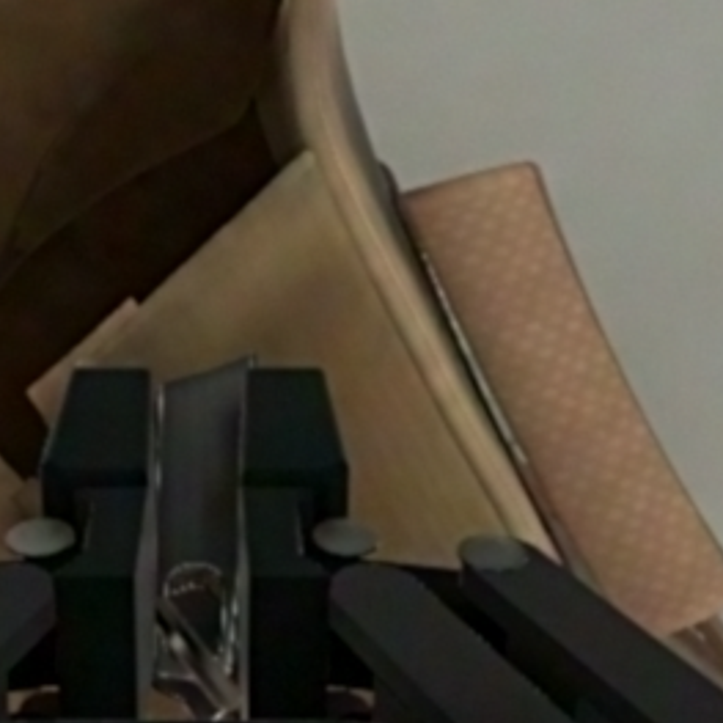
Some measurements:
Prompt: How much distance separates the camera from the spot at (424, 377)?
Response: I'd say 12.6 cm.

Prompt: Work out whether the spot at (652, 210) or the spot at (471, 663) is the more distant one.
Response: The more distant is the spot at (652, 210).

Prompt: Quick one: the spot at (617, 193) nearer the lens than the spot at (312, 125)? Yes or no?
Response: No

